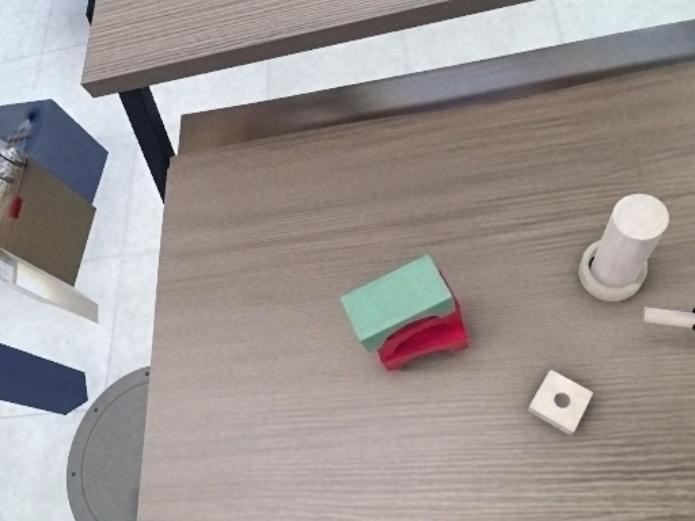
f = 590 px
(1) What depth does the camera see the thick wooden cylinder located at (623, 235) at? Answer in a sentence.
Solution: It's about 13.0 inches away.
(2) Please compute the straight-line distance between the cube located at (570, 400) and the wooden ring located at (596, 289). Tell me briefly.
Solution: Best guess: 3.1 inches.
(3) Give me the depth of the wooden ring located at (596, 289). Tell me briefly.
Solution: Depth: 15.7 inches.
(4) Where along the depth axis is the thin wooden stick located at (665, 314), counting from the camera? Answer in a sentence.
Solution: The depth is 13.6 inches.
